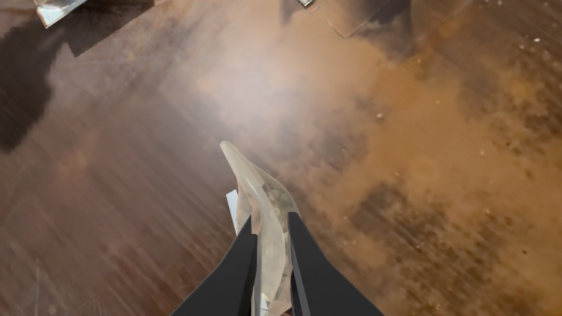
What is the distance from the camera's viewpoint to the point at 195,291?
0.214ft

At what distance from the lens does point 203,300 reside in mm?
62

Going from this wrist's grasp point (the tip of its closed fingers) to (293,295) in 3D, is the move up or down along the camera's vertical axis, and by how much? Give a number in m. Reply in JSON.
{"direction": "down", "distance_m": 0.018}

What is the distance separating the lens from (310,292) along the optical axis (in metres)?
0.064

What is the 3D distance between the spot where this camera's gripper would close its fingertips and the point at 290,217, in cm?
1.2

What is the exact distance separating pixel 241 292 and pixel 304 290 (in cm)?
1.3

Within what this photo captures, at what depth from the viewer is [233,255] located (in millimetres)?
79

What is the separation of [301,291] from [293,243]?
0.016m

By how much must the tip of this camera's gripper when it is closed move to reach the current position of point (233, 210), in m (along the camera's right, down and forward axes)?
(-0.032, 0.015, 0.120)

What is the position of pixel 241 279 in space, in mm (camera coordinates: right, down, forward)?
(-8, 26, 69)

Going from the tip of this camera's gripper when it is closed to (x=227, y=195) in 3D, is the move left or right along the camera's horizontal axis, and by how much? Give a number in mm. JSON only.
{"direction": "left", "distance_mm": 37}

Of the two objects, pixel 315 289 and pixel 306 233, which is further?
pixel 306 233

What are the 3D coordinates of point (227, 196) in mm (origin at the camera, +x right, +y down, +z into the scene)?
(-40, 29, 238)

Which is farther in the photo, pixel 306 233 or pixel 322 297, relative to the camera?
pixel 306 233

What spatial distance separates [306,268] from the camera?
0.073 m

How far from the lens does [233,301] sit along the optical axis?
0.202 feet

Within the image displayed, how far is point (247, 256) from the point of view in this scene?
0.079 metres

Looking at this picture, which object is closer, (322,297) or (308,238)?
(322,297)

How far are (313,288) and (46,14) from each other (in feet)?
0.998

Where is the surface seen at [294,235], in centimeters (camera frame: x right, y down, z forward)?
(0.4, 2.2, 9.0)

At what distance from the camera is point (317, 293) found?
0.064 m

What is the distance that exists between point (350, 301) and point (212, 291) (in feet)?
0.090

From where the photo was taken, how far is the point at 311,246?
0.083 meters
